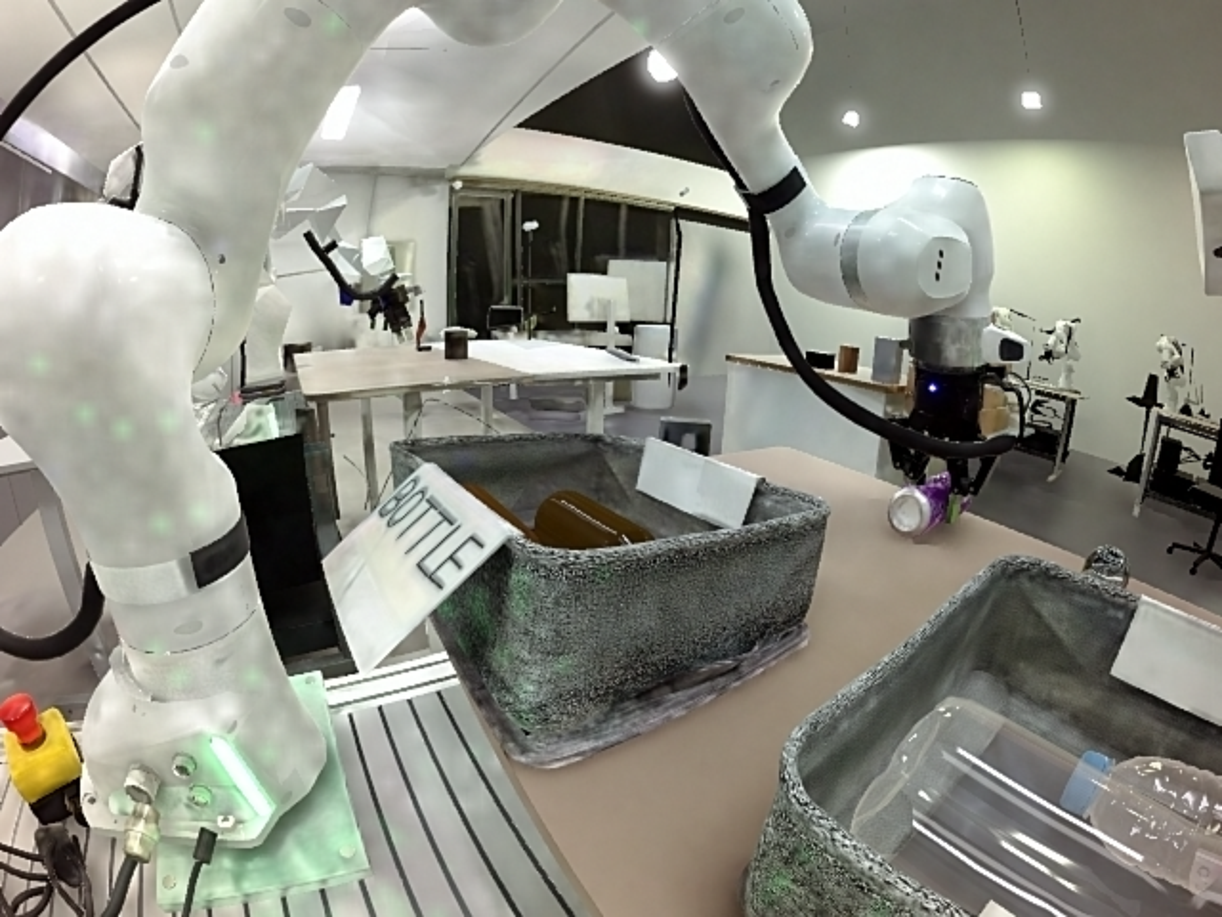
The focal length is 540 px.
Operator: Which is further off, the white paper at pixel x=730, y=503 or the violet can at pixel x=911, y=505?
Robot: The violet can
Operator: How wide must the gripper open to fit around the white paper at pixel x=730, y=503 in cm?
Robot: 4.7 cm
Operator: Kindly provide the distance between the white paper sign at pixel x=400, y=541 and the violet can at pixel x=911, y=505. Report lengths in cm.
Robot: 47.6 cm
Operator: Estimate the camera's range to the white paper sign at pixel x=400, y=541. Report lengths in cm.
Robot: 26.5 cm
